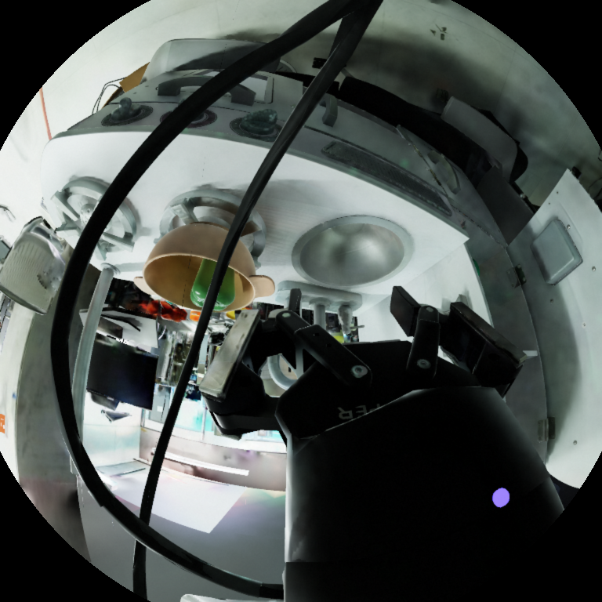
In the tool frame, the up-or-down offset from the tool line to the tap knob at column 345, row 316 is 12 cm down.
Looking down the gripper's axis, the fingertips are behind the oven knob at column 249, row 124 by 6 cm.
The lateral offset of the oven knob at column 249, row 124 from the gripper fingertips is 8 cm to the left.
Counting only the direction the gripper points, the sink bowl at column 325, row 252 is ahead of the jaw tips by 20 cm.
To line the gripper up with the oven knob at column 249, row 124 in its own frame, it must move 15 cm up.
